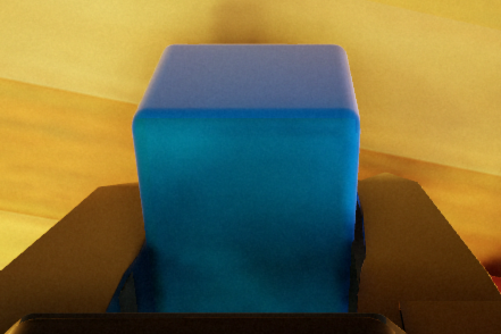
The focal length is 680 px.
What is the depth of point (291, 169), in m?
0.087
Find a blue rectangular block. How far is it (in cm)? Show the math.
Location: (227, 163)
Edge pixels: (137, 178), (357, 178)
Apparent size = 357 - 137 = 220 px
Physical size ≈ 2.8 cm
Distance = focal length × physical size / apparent size = 680 × 2.8 / 220 = 8.7 cm
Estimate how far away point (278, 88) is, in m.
0.091
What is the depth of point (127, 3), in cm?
11.9
